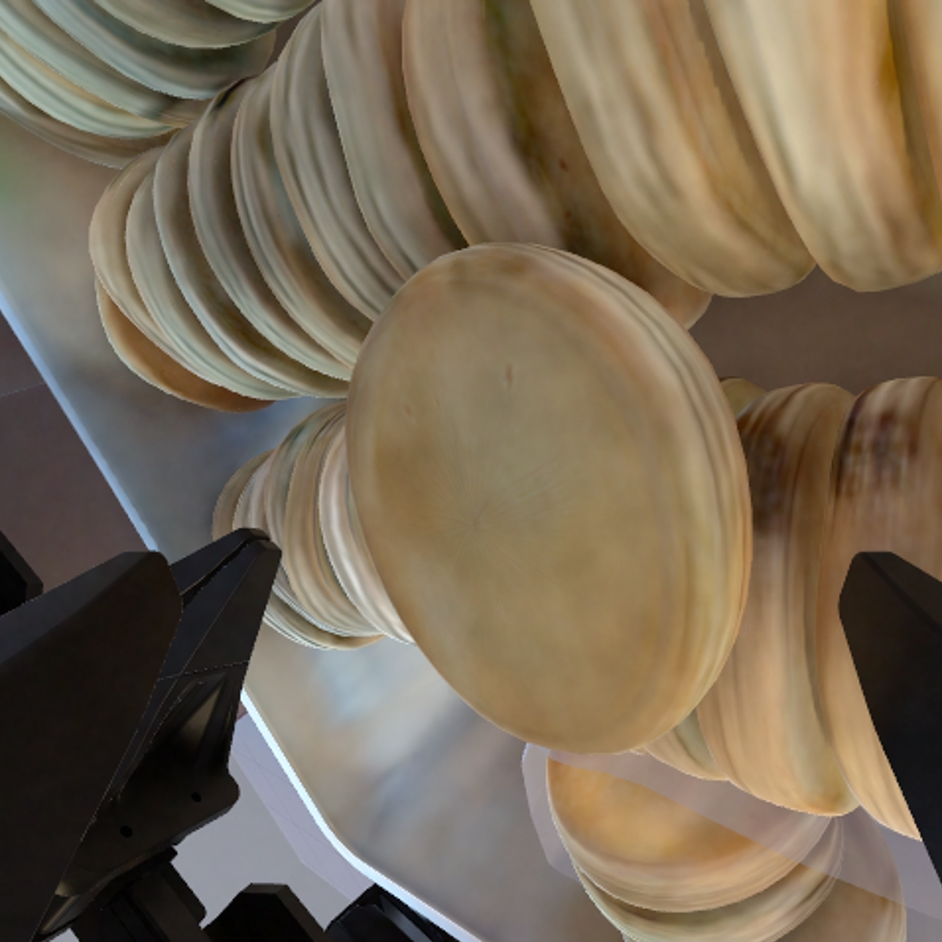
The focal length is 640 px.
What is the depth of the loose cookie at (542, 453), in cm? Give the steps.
True size ≈ 8.8 cm
Opposite edges: (487, 244), (621, 752)
Apparent size = √((621 − 487)² + (752 − 244)²) = 525 px
Depth = focal length × true size ÷ apparent size = 640 × 8.8 ÷ 525 = 10.7 cm
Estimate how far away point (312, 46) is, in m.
0.141
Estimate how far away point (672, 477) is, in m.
0.088
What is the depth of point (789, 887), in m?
0.187
